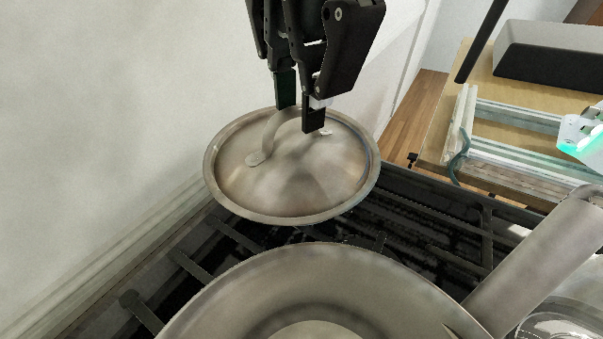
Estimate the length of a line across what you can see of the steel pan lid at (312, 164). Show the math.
Actual size ≈ 18.8 cm
Endpoints: (202, 164), (380, 164)
Apparent size = 380 - 202 = 178 px
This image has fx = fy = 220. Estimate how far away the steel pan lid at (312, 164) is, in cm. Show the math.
Distance = focal length · actual size / apparent size = 220 · 18.8 / 178 = 23.2 cm
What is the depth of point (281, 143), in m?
0.239
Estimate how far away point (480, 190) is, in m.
1.504
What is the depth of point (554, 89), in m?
0.711
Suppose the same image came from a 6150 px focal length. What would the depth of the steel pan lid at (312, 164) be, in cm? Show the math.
Distance = focal length · actual size / apparent size = 6150 · 18.8 / 178 = 649.6 cm
